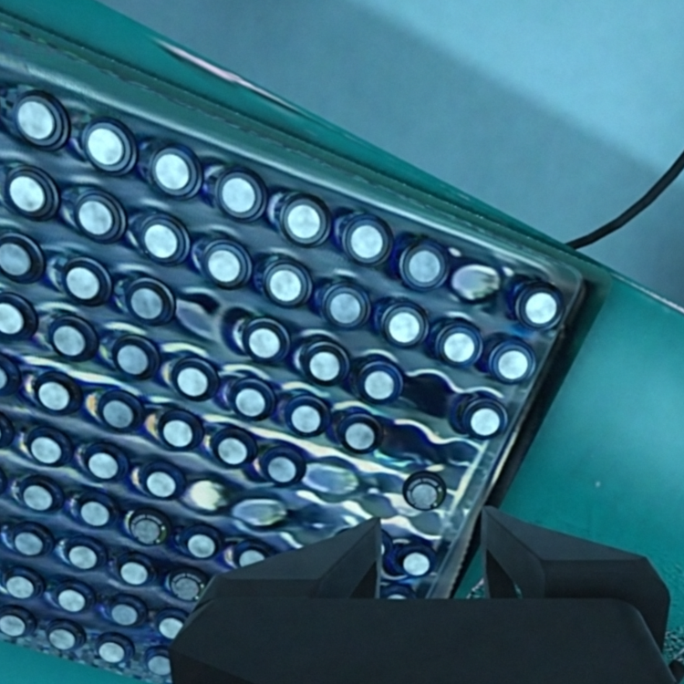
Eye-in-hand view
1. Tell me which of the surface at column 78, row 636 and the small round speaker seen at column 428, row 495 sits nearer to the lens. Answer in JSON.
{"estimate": "small round speaker seen at column 428, row 495"}
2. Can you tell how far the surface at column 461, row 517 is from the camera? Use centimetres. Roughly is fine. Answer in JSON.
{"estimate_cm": 20}
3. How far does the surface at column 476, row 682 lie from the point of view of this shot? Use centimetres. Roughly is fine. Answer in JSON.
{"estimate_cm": 7}
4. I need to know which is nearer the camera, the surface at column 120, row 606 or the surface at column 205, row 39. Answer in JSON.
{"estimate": "surface at column 120, row 606"}
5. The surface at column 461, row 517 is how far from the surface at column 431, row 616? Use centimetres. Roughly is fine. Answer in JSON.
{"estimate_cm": 12}
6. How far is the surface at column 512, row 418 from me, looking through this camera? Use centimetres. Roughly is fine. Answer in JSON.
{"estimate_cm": 19}
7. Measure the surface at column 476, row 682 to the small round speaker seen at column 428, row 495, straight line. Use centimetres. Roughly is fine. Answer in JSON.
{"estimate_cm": 13}
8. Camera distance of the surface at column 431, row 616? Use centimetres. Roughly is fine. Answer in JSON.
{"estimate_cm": 8}
